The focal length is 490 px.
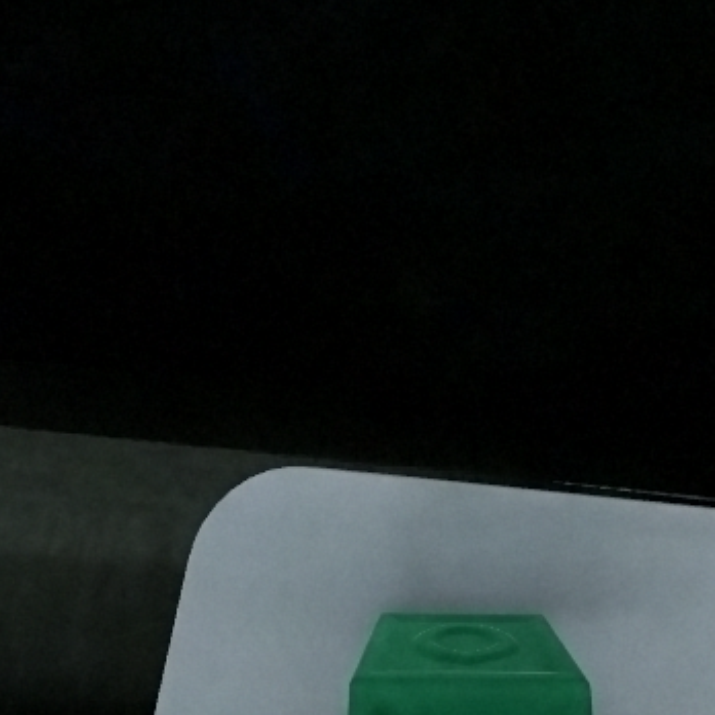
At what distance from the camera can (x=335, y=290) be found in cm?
41.9

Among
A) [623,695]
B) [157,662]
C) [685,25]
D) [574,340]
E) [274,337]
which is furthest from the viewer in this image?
[157,662]

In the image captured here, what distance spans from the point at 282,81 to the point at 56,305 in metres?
0.502

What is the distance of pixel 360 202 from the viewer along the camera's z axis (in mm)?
268

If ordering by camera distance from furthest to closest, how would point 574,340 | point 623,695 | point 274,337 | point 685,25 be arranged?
point 274,337 > point 574,340 > point 623,695 > point 685,25

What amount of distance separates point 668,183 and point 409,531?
0.194 metres

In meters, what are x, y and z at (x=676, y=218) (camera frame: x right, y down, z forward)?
(0.170, -0.074, 0.226)

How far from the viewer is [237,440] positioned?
988mm

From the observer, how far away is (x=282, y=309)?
0.495m

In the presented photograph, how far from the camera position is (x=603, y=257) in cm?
28.2

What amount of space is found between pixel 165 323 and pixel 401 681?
1.856 feet

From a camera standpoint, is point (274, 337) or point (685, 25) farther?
point (274, 337)

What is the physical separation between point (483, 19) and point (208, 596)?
0.744 feet

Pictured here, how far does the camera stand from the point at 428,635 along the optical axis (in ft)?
0.462

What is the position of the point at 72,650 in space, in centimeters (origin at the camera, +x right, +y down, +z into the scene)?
(-45.5, 48.2, 95.6)

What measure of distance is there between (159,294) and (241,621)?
37.0cm

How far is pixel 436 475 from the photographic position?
910mm

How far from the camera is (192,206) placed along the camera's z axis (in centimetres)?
30.7

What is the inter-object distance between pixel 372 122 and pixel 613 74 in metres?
0.096

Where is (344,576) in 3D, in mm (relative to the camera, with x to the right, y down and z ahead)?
(-2, 83, 198)

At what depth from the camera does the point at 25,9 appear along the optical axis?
0.595 ft

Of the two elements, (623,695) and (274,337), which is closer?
(623,695)
